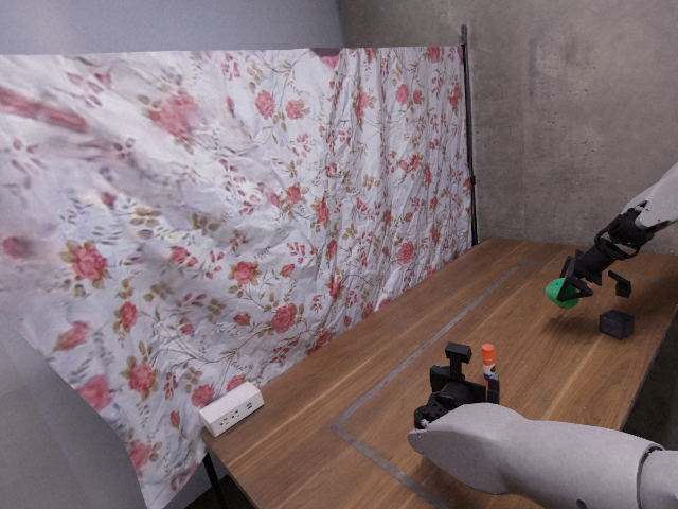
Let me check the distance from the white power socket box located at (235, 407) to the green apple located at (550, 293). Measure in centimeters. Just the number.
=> 83.5
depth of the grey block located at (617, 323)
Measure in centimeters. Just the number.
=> 95.5
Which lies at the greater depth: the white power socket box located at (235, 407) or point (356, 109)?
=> point (356, 109)
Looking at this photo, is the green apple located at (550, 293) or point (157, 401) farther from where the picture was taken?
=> green apple located at (550, 293)
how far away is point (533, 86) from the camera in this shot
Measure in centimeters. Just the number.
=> 146.6
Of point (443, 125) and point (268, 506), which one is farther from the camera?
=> point (443, 125)
